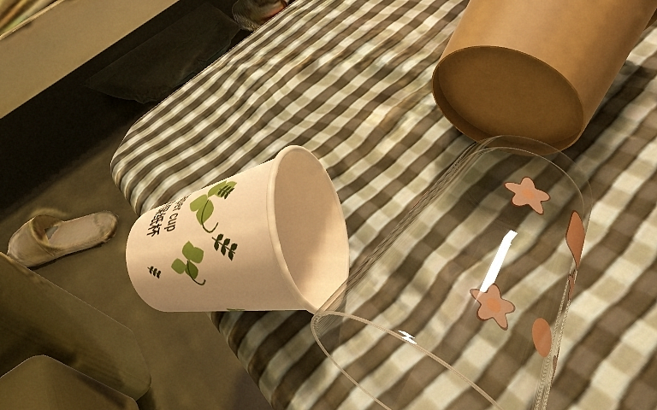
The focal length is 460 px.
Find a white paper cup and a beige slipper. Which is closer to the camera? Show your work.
White paper cup: pixel (287, 225), depth ≈ 23.5 cm
Beige slipper: pixel (47, 235), depth ≈ 107.6 cm
Depths: 23.5 < 107.6
Closer: white paper cup
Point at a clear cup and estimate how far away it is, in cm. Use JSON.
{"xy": [491, 313], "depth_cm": 12.1}
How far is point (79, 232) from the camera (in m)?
1.050
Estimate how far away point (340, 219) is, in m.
0.227
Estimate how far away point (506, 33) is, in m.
0.183
